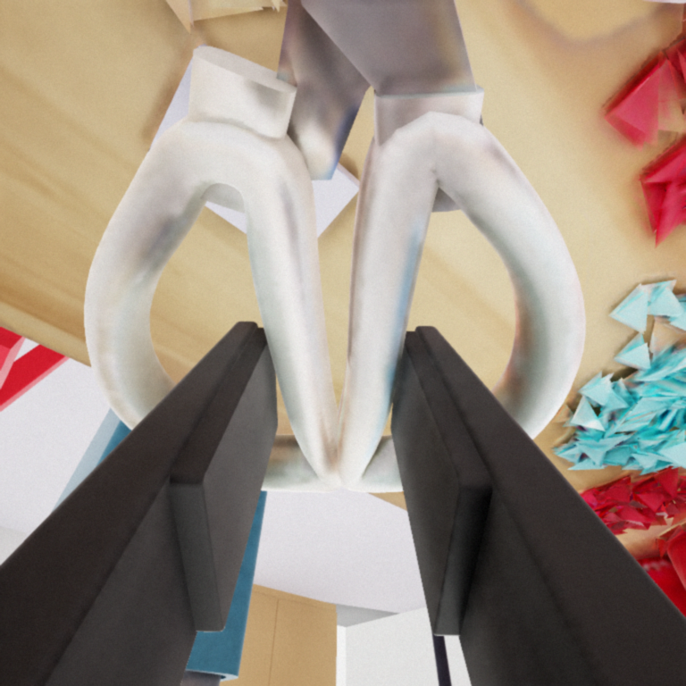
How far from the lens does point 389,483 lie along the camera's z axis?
0.09 m

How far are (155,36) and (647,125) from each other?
15.9 cm

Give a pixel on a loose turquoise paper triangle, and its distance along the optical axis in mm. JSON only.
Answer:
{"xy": [641, 357], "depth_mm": 197}

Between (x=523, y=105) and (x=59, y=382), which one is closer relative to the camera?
(x=523, y=105)

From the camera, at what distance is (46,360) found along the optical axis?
2.843ft

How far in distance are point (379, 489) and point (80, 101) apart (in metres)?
0.15

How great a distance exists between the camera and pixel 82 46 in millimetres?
117

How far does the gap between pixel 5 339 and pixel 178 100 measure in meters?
0.66

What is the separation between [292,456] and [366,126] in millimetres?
111

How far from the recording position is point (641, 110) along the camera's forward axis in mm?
125

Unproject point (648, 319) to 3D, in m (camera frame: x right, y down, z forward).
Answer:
(0.150, -0.012, 0.188)

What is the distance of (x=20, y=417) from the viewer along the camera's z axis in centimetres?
147.2

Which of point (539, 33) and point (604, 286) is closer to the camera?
point (539, 33)

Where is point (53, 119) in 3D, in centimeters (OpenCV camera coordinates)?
(-9.8, -7.6, 13.0)

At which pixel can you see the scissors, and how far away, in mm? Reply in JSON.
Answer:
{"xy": [447, 164], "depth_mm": 44}

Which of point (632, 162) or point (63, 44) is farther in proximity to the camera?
point (632, 162)

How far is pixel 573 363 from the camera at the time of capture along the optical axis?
2.56 inches

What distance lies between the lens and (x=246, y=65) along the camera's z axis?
0.04m

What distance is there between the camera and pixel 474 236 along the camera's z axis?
159 mm

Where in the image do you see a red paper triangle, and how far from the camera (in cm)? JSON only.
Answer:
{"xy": [641, 103], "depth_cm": 12.3}
